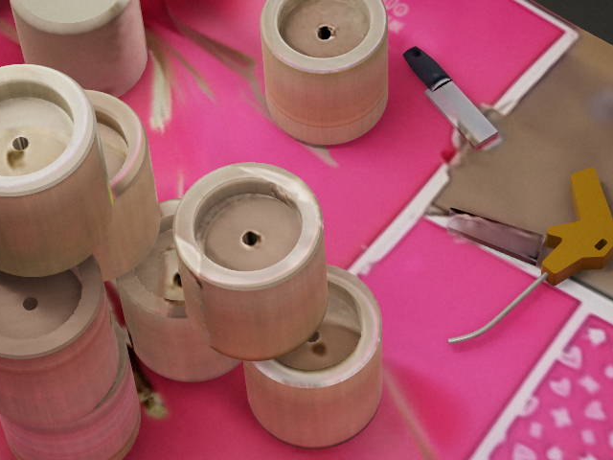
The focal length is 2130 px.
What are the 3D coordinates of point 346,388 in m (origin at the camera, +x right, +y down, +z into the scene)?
(0.035, 0.138, 1.854)

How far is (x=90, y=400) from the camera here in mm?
1810

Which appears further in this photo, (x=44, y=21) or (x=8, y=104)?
(x=44, y=21)

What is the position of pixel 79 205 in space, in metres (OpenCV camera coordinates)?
(-0.179, -0.019, 1.688)

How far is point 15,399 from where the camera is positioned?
1.78m

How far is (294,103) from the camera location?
2070mm

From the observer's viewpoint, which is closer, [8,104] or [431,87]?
[8,104]

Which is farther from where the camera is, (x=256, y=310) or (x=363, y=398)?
(x=363, y=398)

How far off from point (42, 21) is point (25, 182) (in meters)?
0.44

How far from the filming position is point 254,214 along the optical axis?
1.80 m

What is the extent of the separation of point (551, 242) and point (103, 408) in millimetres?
477

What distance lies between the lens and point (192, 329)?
189.6 cm

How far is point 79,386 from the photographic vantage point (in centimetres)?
178.0

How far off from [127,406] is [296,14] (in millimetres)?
436

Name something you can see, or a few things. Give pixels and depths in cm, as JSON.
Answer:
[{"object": "grey scraper", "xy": [463, 107], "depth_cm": 213.5}, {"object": "beige cylinder", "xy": [349, 80], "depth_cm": 203.1}]

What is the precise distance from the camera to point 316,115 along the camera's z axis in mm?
2073

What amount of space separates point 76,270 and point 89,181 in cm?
11.3

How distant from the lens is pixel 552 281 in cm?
202.3
